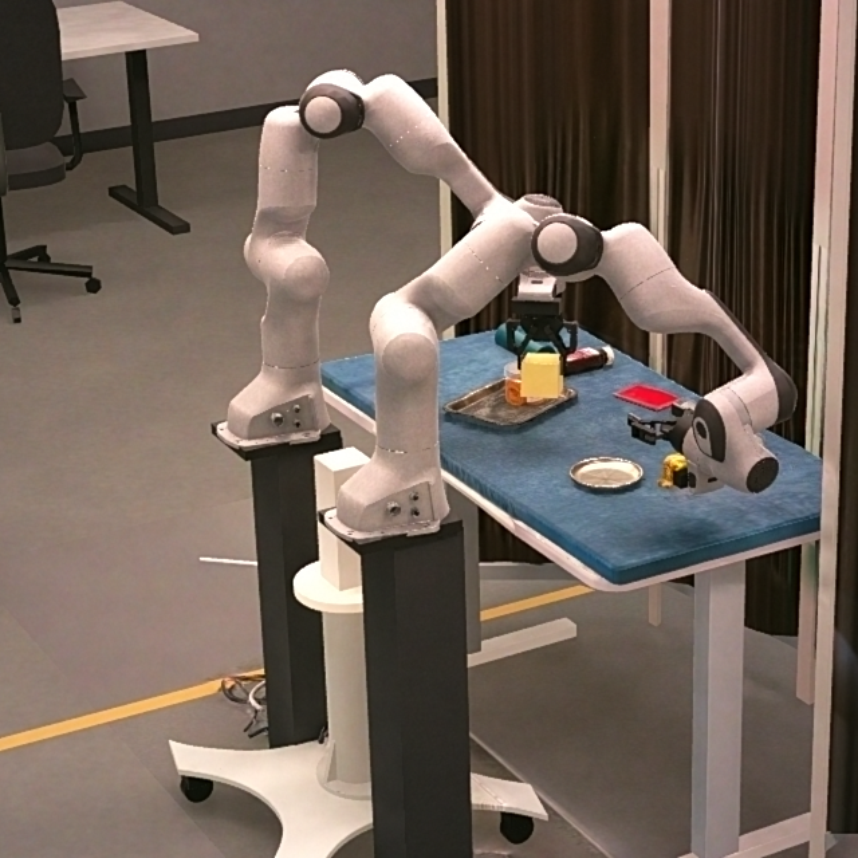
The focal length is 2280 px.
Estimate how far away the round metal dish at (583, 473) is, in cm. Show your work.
Actual size ≈ 13.3 cm
Edge pixels: (570, 474), (642, 474)
Apparent size = 642 - 570 = 72 px
Depth = focal length * actual size / apparent size = 2280 * 13.3 / 72 = 421.2 cm
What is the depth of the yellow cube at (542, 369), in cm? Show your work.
Actual size ≈ 8.7 cm
Edge pixels: (541, 397), (543, 354)
Apparent size = sqrt((543 - 541)^2 + (397 - 354)^2) = 43 px
Depth = focal length * actual size / apparent size = 2280 * 8.7 / 43 = 461.3 cm
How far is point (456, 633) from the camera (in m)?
4.11
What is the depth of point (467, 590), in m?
5.07
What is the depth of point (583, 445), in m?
4.37
